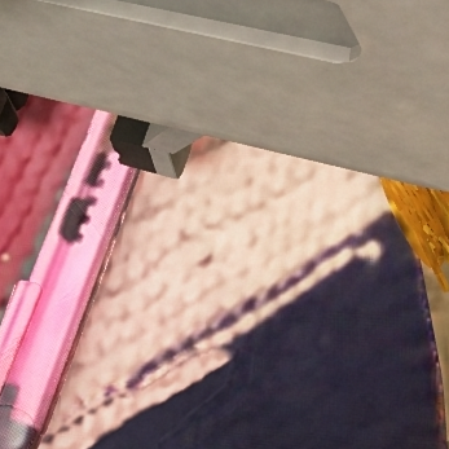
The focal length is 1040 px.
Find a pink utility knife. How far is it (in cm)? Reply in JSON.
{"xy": [27, 351], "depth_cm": 25.9}
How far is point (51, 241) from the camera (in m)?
0.268
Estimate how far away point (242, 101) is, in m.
0.176
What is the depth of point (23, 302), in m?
0.261
